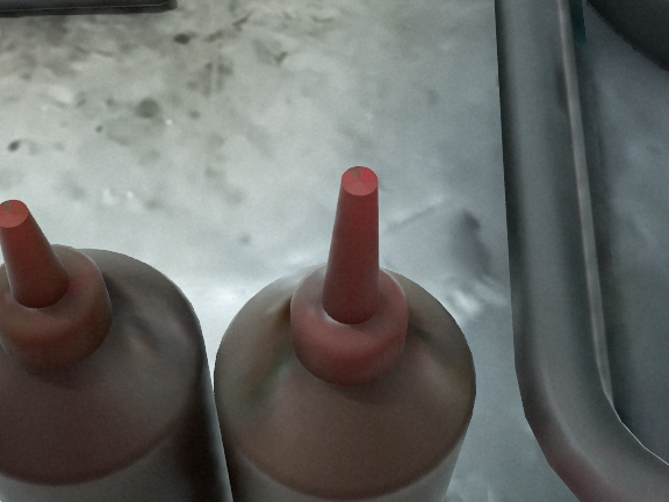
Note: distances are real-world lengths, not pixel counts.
point x=631, y=460 distance from point x=410, y=472 ... 4.6 cm
camera-to-point x=201, y=418 distance ... 24.6 cm
nearer item, point x=631, y=460 vs point x=387, y=181 ... Point x=631, y=460
distance between point x=515, y=432 and point x=201, y=418 ... 14.8 cm
estimated depth of point x=515, y=432 ... 35.7 cm
